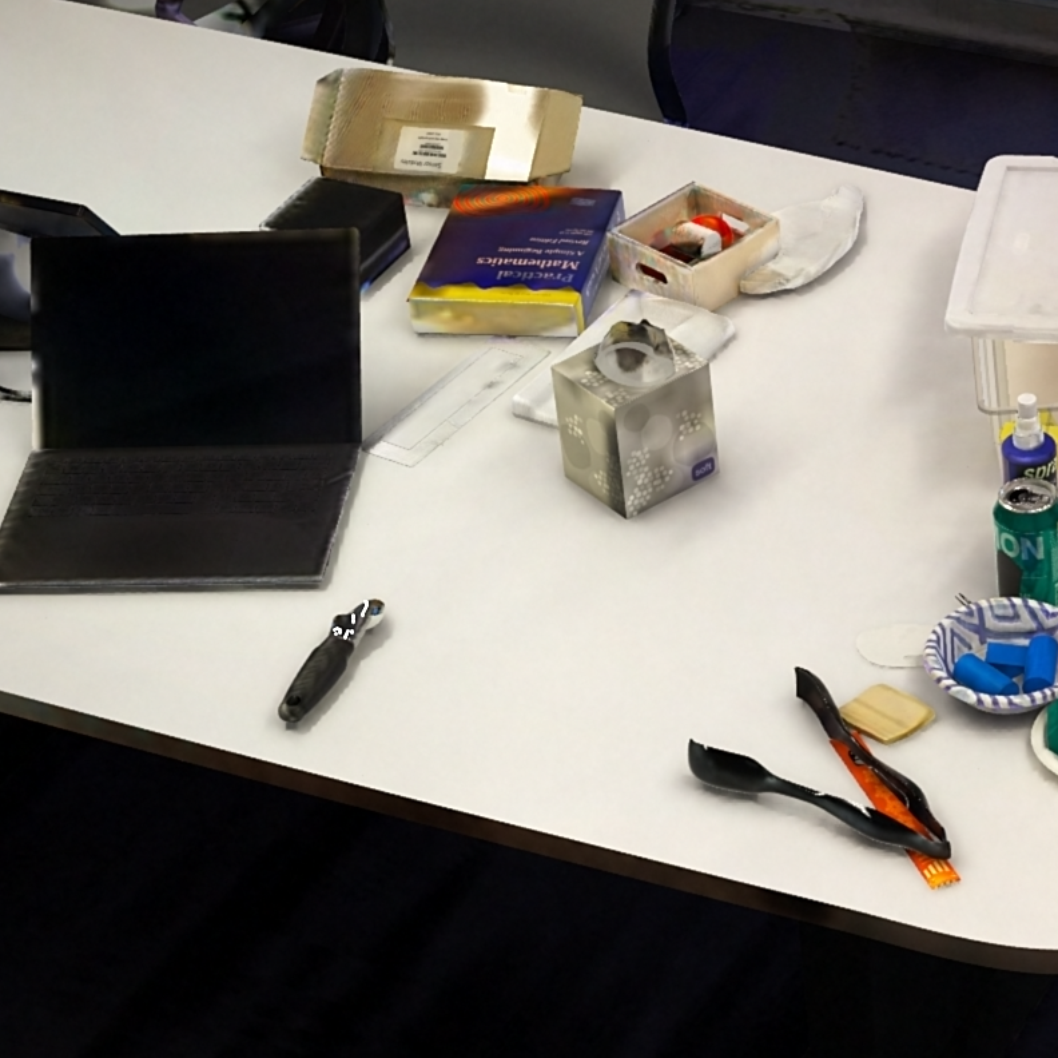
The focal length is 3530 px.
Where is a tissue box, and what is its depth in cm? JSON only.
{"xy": [632, 454], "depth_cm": 341.3}
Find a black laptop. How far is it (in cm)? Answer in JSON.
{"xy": [253, 472], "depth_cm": 355.1}
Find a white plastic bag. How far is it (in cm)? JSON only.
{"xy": [830, 223], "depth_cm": 381.5}
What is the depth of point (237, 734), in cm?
324.1
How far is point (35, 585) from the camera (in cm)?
343.9
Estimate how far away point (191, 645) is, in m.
3.354
